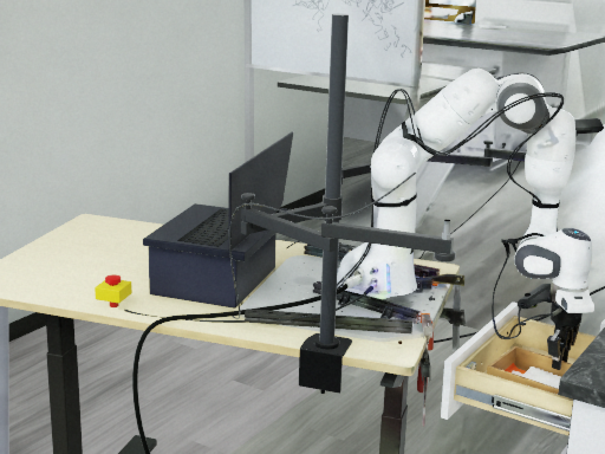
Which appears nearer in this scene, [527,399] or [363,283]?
[527,399]

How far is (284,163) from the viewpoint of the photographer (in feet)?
8.55

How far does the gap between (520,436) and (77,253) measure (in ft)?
5.89

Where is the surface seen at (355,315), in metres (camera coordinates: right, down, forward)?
(0.129, 0.217, 2.313)

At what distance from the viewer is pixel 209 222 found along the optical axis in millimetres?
2487

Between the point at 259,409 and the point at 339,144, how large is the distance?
1870mm

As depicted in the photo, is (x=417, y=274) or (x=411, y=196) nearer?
(x=411, y=196)

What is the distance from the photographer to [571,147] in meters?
2.16

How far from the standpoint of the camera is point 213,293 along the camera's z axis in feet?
7.73

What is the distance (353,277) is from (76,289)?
72.3cm

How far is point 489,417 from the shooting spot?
11.822 ft

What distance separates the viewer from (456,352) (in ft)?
7.58

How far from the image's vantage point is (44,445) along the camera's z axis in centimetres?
337.2

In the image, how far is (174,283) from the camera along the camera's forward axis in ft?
7.82

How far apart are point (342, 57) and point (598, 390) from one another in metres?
0.91

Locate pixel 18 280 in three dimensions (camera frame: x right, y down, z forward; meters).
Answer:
(-0.751, 0.142, 2.483)

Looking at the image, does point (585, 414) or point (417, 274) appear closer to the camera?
point (585, 414)
